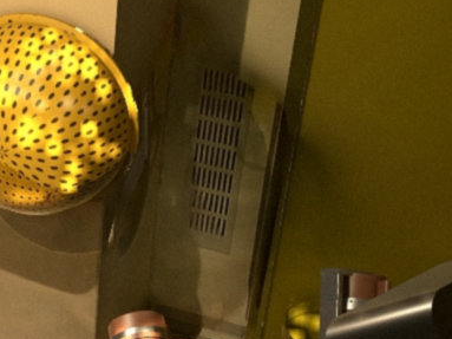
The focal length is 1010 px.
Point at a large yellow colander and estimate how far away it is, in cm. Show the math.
Location: (26, 150)
Endpoints: (4, 15), (66, 208)
Size in the image = √((66 - 4)² + (208 - 15)²) = 203 px
Physical size ≈ 21.9 cm
Depth = focal length · physical size / size in the image = 1010 · 21.9 / 203 = 109.0 cm
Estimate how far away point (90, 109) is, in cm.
104.2
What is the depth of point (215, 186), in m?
1.397
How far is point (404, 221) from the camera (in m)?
1.333
